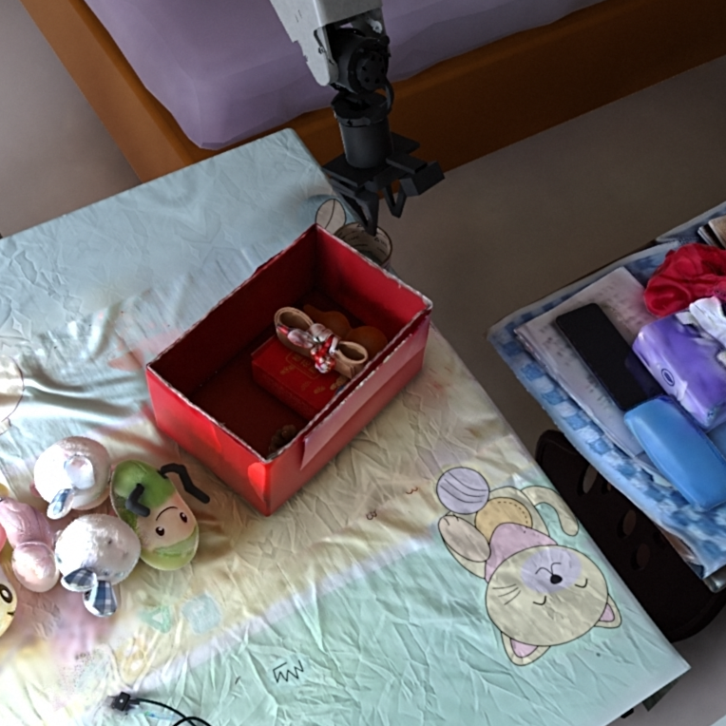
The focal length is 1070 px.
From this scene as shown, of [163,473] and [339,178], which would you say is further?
[339,178]

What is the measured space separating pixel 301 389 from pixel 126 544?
0.279 metres

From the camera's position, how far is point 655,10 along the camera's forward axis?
8.126 ft

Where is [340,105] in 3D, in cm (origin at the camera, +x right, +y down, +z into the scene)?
(-2.6, -29.6, 124.2)

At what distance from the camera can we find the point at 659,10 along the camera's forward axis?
2487mm

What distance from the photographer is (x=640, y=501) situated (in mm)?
1234

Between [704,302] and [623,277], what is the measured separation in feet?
0.427

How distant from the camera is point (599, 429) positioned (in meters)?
1.283

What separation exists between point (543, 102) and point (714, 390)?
140.5 centimetres

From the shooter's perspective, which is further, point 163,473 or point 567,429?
point 567,429

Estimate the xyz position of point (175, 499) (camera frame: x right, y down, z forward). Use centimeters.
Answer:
(-19.6, 14.2, 111.2)

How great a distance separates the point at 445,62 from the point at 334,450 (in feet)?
4.254

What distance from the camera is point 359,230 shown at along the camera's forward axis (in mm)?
1374

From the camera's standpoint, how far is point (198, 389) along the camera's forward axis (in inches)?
49.69

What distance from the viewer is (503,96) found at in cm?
240.1

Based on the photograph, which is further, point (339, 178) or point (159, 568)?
point (339, 178)

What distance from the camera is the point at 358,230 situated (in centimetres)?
137.4
